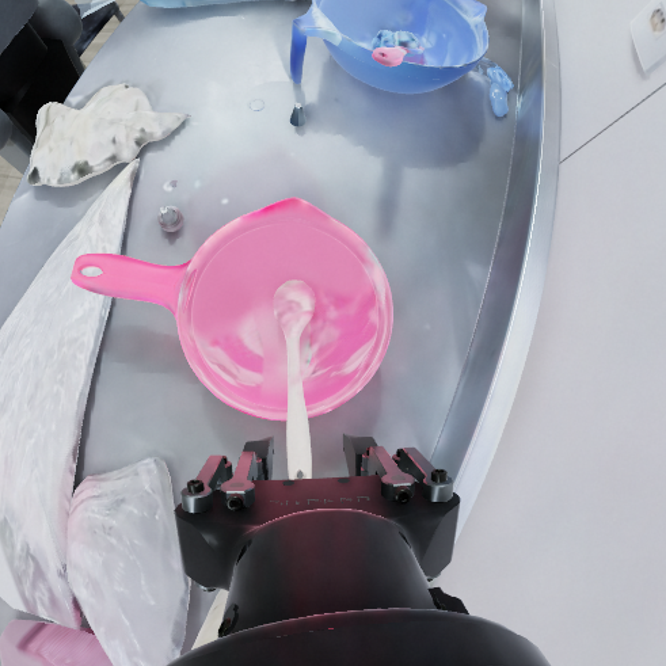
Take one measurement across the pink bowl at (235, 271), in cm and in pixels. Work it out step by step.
Physical size ≈ 16.3 cm
Edges: (188, 362), (313, 205)
Size in pixels = √((313 - 188)² + (362 - 205)²) = 201 px
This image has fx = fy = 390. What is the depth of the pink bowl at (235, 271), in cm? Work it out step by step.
Distance = focal length × physical size / size in pixels = 390 × 16.3 / 201 = 31.6 cm
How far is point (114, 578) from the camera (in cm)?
31.4
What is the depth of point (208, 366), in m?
0.319
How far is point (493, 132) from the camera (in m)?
0.360
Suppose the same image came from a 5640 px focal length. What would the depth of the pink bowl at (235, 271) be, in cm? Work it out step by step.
Distance = focal length × physical size / size in pixels = 5640 × 16.3 / 201 = 457.4 cm
